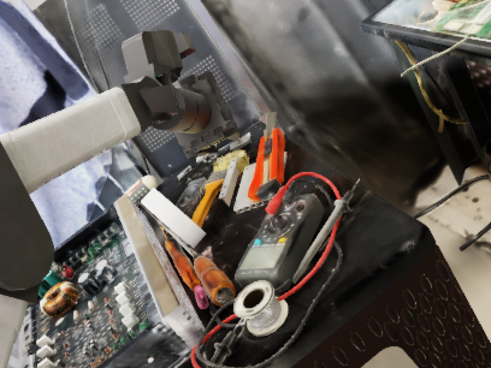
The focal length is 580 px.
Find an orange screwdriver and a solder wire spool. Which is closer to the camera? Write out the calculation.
Orange screwdriver: at (173, 250), depth ≈ 73.6 cm
Solder wire spool: at (248, 307), depth ≈ 57.4 cm
Comparison: 57.4 < 73.6
Closer: solder wire spool
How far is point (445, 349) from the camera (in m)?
0.618
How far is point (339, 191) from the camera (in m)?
0.675
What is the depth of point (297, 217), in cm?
63.2
